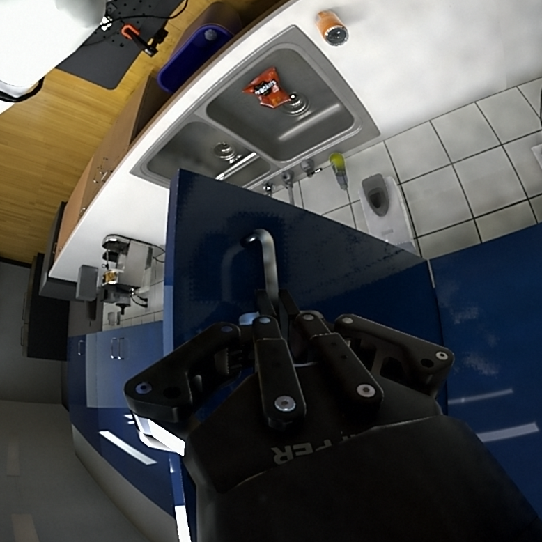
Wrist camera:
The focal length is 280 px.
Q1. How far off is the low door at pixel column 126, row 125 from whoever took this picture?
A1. 47.0 inches

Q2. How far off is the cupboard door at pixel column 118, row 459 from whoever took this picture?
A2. 44.0 inches

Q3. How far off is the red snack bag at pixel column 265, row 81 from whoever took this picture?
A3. 29.7 inches

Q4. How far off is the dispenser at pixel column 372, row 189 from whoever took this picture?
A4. 32.6 inches

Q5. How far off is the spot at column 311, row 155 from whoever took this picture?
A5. 39.8 inches

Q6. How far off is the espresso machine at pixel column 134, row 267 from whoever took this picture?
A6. 60.0 inches

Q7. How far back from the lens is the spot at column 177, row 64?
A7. 40.8 inches

